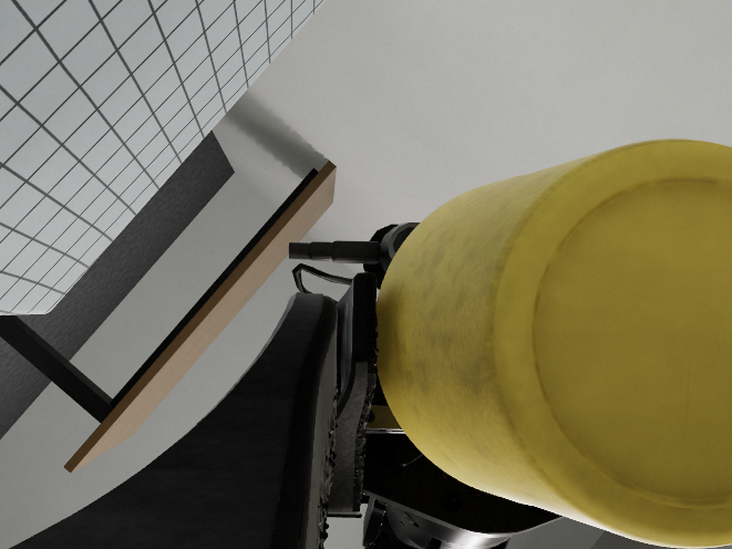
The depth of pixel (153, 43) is fifty-nine centimetres.
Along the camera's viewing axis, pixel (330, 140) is one hundred eighty-nine centimetres out.
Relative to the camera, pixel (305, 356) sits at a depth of nine centimetres.
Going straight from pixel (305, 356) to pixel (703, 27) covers sixty-one centimetres.
